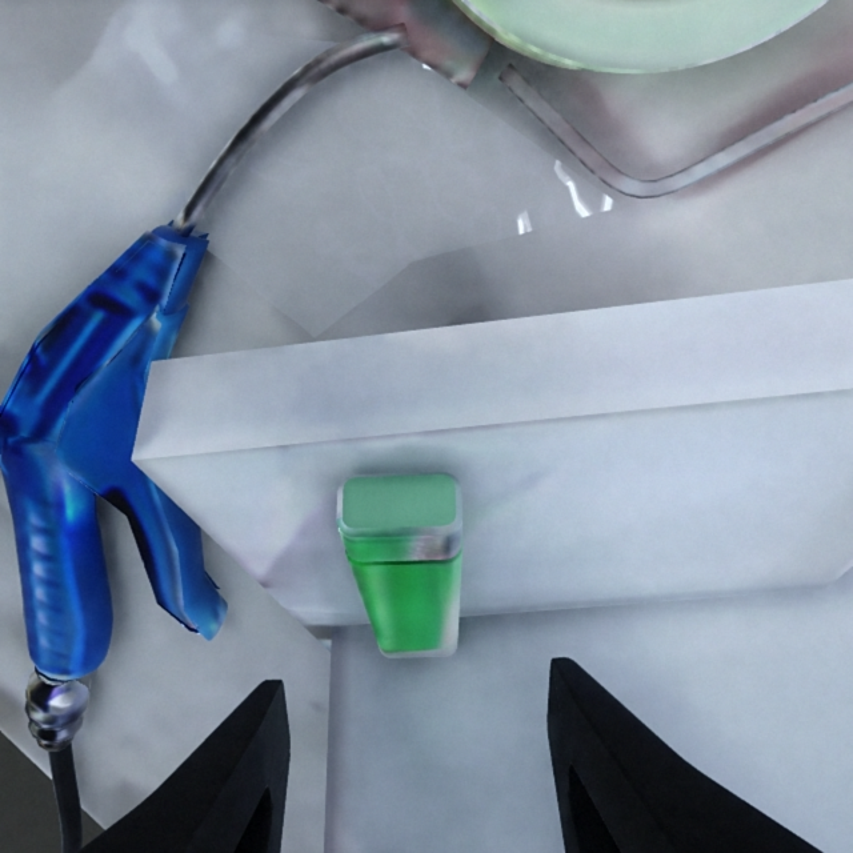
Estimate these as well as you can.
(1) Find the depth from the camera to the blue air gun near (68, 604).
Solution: 10.2 in
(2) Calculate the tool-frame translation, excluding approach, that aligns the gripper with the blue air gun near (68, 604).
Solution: left by 4.8 in / down by 3.1 in
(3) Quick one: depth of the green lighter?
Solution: 4.6 in
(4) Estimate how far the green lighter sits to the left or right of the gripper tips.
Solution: left by 0.1 in
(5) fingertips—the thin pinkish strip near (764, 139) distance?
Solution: 6.7 in
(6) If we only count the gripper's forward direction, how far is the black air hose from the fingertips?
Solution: 6.1 in
